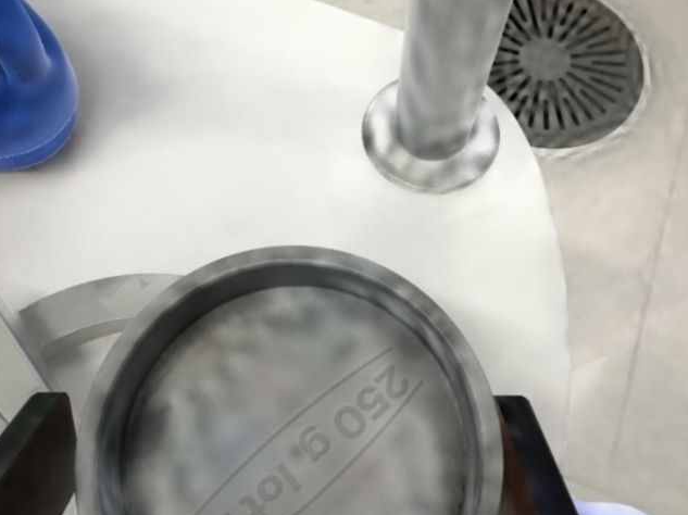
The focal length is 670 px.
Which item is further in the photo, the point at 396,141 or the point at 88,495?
the point at 396,141

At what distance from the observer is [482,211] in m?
0.211

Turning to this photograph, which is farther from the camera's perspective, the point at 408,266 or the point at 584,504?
the point at 408,266

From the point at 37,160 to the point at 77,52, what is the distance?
4.5 cm

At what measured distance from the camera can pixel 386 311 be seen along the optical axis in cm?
12.1

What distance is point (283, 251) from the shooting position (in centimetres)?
11.3

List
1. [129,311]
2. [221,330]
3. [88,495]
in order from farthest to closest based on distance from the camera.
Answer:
[129,311] > [221,330] > [88,495]

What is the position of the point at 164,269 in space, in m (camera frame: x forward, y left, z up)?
(0.203, 0.055, -0.004)

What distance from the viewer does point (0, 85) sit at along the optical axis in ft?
0.585

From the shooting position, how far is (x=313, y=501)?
4.38 inches

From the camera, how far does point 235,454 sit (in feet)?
0.374

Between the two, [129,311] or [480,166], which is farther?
[480,166]

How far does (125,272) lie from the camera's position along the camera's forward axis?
202 mm

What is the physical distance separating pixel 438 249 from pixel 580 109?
1.996 feet

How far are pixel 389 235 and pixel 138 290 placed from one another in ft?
0.251

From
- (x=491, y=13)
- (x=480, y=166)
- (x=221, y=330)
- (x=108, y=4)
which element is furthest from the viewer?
(x=108, y=4)

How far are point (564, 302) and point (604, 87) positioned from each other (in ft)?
2.076

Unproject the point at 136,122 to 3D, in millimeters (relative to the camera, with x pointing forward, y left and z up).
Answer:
(221, 69, 45)

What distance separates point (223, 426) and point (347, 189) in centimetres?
11.2

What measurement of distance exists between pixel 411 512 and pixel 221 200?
0.128 metres

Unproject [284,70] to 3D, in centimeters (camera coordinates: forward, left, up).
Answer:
(22.9, 2.0, 6.4)

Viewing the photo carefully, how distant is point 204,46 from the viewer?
0.232m

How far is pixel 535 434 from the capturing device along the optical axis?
116 mm
